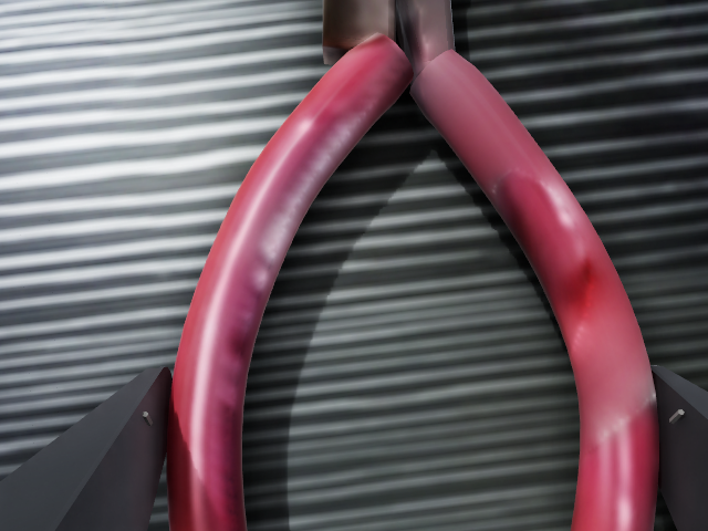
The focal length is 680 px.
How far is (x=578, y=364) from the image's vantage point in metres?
0.07

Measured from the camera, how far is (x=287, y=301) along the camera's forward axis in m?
0.08

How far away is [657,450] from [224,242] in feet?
0.15

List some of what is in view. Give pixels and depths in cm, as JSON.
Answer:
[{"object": "red-handled pliers", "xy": [197, 440], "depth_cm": 6.5}]

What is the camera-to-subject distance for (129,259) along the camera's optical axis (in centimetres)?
8.0

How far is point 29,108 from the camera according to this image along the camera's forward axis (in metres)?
0.08

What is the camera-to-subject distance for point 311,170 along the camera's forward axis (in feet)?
0.23

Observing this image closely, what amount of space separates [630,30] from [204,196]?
5.6 cm

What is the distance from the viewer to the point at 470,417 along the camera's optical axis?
0.08 meters

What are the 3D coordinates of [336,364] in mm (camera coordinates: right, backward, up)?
(-2, -78, -11)

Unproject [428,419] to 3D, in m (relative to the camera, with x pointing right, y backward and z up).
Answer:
(0.009, -0.077, -0.018)

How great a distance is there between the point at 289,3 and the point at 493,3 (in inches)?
1.00

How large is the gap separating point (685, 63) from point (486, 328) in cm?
4.1

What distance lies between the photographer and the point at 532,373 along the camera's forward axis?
0.257 feet

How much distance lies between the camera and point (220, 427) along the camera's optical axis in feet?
0.21
